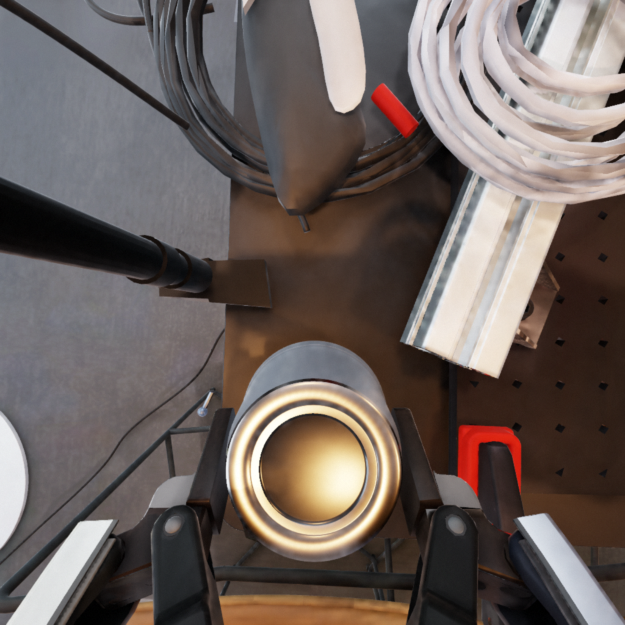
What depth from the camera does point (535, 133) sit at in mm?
121

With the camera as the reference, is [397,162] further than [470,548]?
Yes

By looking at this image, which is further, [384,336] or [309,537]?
[384,336]

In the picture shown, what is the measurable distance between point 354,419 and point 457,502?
0.038 m

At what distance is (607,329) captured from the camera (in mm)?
184

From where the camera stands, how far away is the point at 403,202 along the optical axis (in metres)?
0.198

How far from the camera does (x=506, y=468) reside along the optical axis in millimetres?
163

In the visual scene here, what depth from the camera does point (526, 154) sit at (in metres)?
0.125

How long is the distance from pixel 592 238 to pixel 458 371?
0.113 meters

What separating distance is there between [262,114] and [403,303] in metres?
0.131

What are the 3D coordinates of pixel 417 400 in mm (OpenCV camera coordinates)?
(66, 55, 195)

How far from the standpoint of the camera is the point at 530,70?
0.451 ft

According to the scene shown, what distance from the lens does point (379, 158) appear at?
18.2 cm

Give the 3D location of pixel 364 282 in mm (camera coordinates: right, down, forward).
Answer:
(33, -19, 197)

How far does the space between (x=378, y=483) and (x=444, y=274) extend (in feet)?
0.336

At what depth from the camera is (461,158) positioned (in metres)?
0.142

